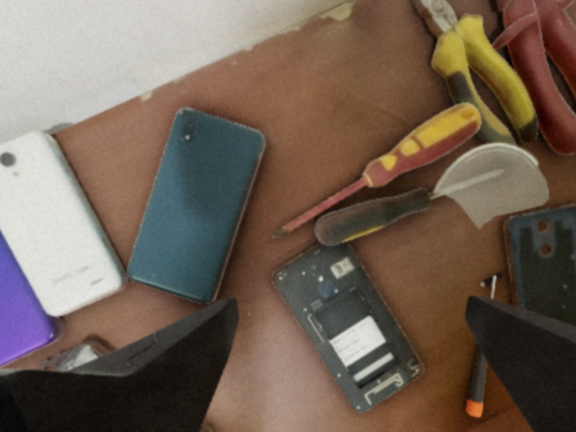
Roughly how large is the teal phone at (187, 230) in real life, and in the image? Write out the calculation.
True size ≈ 14.2 cm
Opposite edges: (168, 292), (223, 119)
Size in the image = √((223 - 168)² + (292 - 119)²) = 182 px
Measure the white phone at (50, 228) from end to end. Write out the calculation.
True size ≈ 13.4 cm
Opposite edges: (5, 143), (90, 303)
Size in the image = √((90 - 5)² + (303 - 143)²) = 181 px
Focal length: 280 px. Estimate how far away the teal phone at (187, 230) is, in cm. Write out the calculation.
Depth = focal length · true size / size in the image = 280 · 14.2 / 182 = 21.8 cm
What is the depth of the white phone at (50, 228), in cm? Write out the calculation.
Depth = focal length · true size / size in the image = 280 · 13.4 / 181 = 20.7 cm
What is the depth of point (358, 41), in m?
0.233
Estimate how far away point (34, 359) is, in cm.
22.9
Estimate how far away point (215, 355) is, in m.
0.088
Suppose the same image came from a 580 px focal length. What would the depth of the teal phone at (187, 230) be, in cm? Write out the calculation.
Depth = focal length · true size / size in the image = 580 · 14.2 / 182 = 45.3 cm
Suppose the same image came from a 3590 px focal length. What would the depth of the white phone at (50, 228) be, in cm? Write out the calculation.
Depth = focal length · true size / size in the image = 3590 · 13.4 / 181 = 265.8 cm
